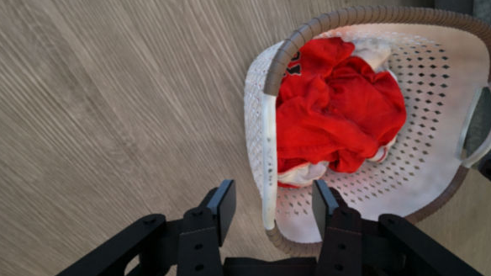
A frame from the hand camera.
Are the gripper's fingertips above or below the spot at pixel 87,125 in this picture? below
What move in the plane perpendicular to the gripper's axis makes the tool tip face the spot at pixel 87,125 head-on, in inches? 8.1 left, then 1.1 up
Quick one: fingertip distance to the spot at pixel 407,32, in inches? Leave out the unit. 8.8
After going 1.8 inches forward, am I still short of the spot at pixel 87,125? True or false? true
